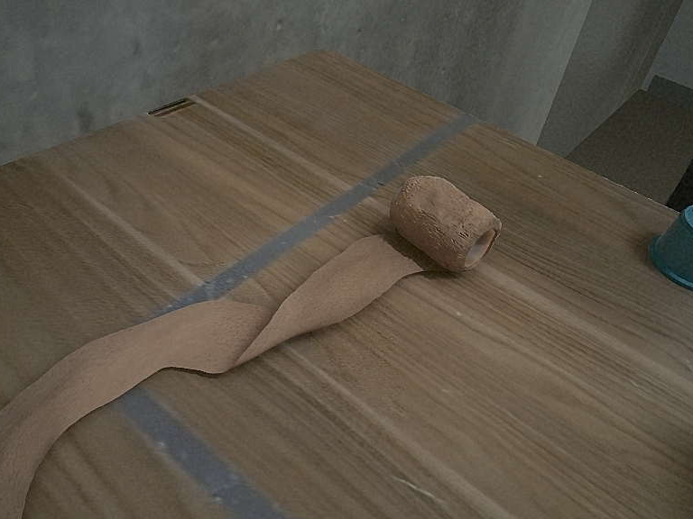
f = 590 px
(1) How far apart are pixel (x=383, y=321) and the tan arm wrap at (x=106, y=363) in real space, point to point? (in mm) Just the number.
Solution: 181
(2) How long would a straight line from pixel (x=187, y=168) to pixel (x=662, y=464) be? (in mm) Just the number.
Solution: 430
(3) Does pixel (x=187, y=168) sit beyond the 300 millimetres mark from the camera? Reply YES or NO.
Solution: YES
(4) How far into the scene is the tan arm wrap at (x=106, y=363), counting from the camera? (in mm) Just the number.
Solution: 353
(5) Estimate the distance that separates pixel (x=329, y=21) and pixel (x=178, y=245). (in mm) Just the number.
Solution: 431
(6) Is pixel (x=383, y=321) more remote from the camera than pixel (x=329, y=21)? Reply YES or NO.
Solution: NO
